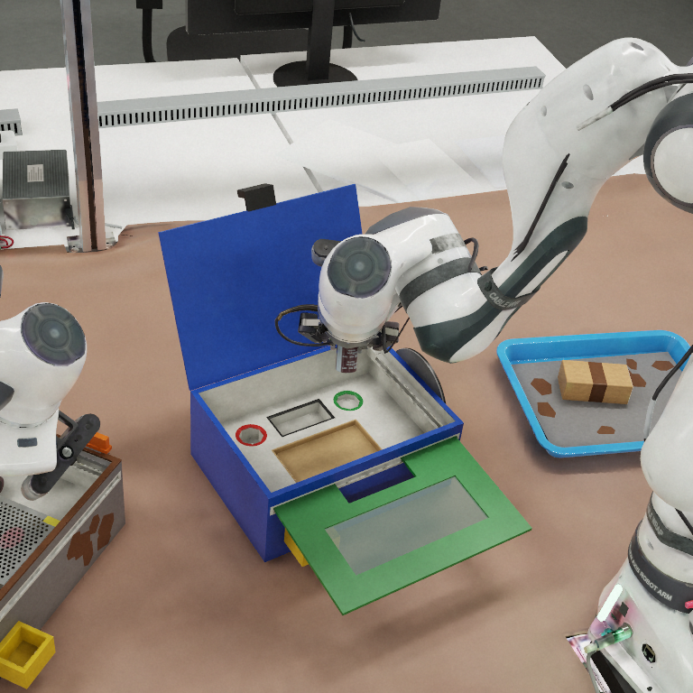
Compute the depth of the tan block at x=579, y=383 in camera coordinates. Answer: 1.65 meters
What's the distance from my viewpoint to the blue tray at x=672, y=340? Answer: 1.79 meters
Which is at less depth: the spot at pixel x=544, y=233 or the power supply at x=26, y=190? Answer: The spot at pixel x=544, y=233
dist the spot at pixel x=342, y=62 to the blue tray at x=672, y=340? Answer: 1.19 meters
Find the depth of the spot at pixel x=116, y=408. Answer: 1.59 meters
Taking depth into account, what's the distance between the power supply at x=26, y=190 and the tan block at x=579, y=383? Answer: 1.02 meters
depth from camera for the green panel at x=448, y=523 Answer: 1.35 meters
